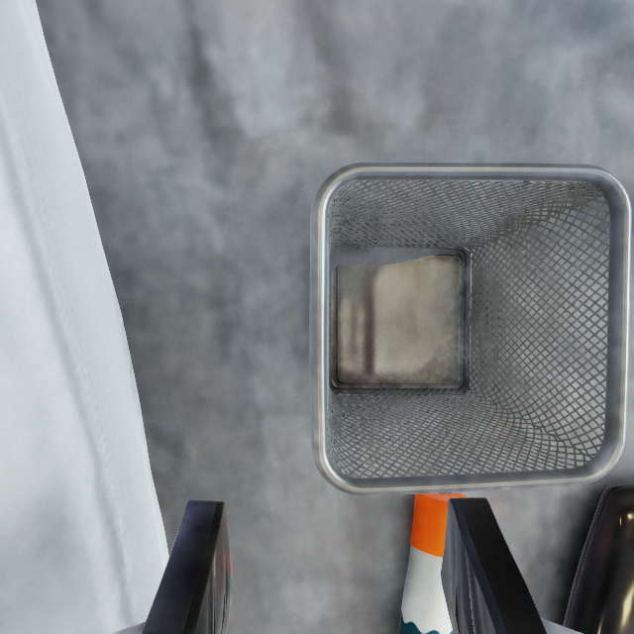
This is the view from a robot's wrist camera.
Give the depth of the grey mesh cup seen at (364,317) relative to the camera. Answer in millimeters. 260
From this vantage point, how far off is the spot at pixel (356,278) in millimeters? 259
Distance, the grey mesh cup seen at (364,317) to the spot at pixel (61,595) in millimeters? 176
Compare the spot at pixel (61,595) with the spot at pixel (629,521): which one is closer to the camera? spot at pixel (61,595)
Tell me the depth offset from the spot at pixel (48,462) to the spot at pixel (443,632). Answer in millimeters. 139
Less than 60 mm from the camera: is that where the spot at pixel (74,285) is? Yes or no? no
